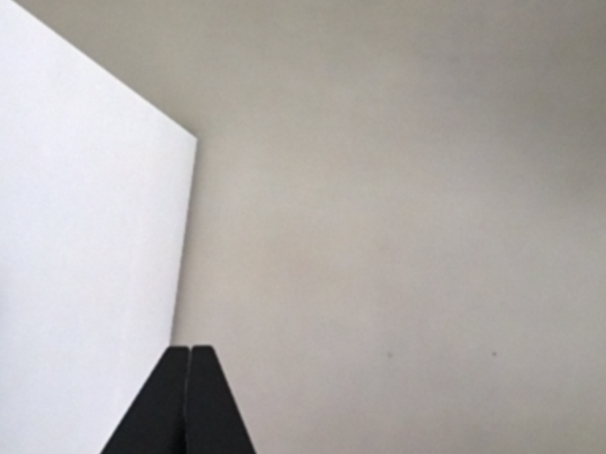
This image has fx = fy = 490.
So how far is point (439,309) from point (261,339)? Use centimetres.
Around 10.3 cm, point to point.
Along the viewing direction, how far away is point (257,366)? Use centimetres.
The camera is 30.0 cm from point (257,366).
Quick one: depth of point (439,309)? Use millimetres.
298 mm.
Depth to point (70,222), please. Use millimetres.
153 mm.
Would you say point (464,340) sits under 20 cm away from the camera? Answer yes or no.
No
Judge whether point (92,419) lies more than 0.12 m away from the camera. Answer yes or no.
Yes
